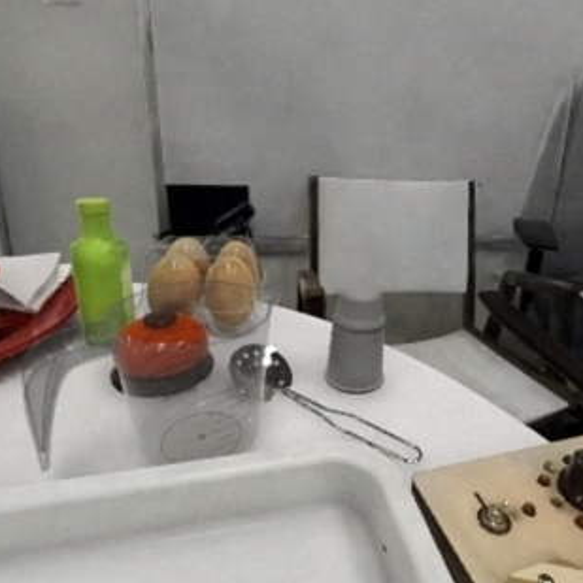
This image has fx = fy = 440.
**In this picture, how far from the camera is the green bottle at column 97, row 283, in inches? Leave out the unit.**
14.0

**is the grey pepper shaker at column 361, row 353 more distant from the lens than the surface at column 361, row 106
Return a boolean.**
false

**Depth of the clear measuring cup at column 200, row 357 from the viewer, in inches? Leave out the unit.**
8.3

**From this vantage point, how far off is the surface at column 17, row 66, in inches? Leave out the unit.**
40.1

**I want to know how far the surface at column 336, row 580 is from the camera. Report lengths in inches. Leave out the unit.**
7.4

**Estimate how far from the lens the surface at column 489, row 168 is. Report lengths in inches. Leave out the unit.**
46.5

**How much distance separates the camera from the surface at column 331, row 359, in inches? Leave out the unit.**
12.6

